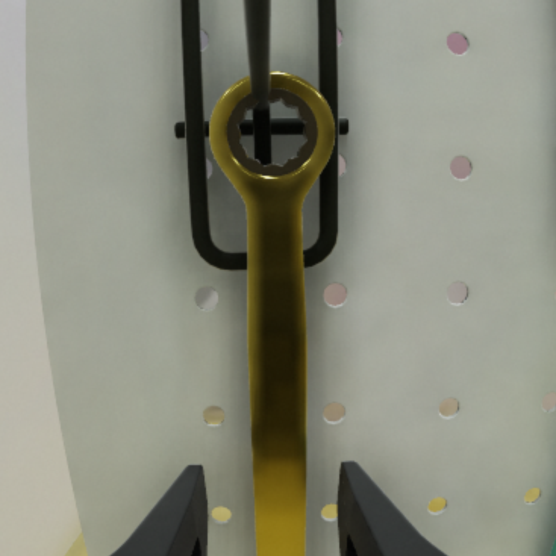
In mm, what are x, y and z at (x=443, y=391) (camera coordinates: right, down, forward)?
(36, 24, 115)

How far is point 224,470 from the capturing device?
0.386ft

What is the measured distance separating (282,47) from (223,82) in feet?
0.044

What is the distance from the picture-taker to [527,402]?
4.57 inches

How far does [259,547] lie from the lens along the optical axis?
0.113m

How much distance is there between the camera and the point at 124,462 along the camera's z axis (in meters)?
0.117

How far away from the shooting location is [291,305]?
0.331ft

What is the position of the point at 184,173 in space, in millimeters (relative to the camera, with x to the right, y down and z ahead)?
(-18, -21, 106)

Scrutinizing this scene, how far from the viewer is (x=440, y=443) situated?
0.117m

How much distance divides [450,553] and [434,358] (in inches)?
2.14

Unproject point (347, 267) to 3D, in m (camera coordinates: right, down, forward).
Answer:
(0.014, -0.002, 0.110)

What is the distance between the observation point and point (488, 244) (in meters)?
0.109

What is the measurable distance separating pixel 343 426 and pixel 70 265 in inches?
2.65

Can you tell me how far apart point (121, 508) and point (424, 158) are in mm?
103

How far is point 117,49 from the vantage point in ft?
0.332

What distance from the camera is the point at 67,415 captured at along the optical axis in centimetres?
11.5

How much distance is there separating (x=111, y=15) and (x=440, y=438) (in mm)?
114

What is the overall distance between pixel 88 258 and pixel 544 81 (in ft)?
0.334
